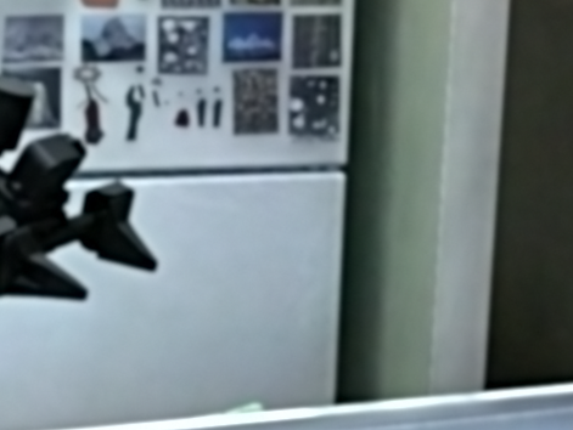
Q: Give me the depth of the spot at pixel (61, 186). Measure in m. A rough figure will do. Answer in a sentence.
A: Its depth is about 1.3 m.
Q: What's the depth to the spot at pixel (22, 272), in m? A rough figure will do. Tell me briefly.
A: Estimated at 1.3 m.
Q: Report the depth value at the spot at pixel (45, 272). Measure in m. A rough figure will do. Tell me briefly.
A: Maybe 1.3 m.
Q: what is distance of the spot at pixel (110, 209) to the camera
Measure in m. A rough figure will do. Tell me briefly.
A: About 1.3 m from the camera.
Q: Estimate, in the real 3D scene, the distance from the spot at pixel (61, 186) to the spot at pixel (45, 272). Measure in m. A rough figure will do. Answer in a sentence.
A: My estimate is 0.1 m.
